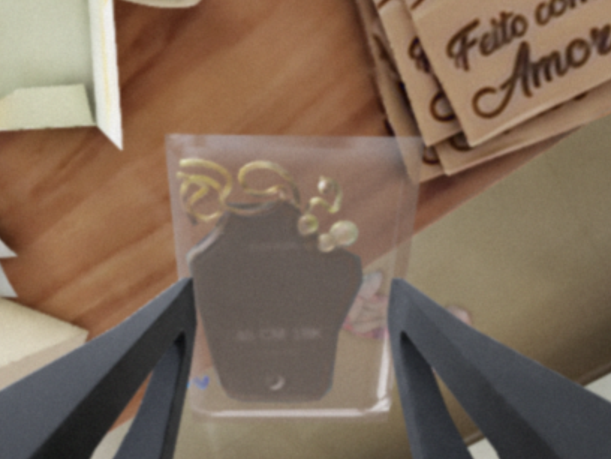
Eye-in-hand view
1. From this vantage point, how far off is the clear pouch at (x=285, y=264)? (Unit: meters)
0.112 meters
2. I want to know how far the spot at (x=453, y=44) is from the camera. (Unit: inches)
7.9 inches
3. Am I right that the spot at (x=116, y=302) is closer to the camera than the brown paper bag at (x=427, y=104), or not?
No
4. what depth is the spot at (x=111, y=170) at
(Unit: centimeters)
23.6 centimeters
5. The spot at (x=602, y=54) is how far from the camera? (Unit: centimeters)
20.5 centimeters
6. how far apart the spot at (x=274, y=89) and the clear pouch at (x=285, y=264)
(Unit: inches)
5.5 inches
